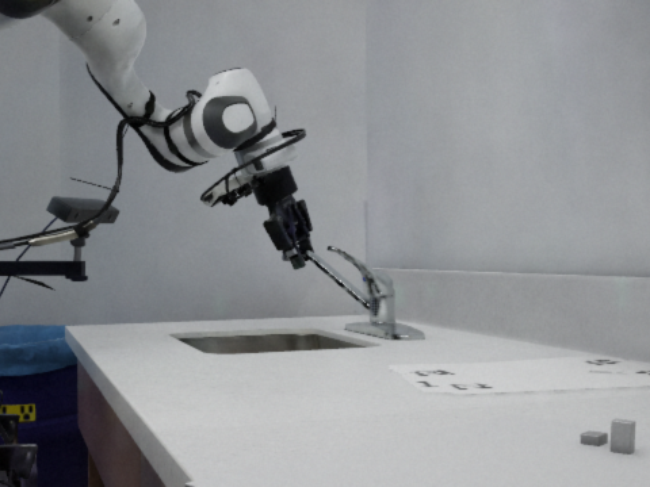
The chrome tap fixture at pixel (373, 282) and the tap plate at pixel (400, 332) sit about 0.11m from each other.
The surface at (572, 69) is at a depth of 1.27m.
The camera's distance to the white sheet at pixel (440, 382) comes out to 0.95m.
From the look of it, the chrome sink tap at pixel (379, 314) is 1.52m from the camera.
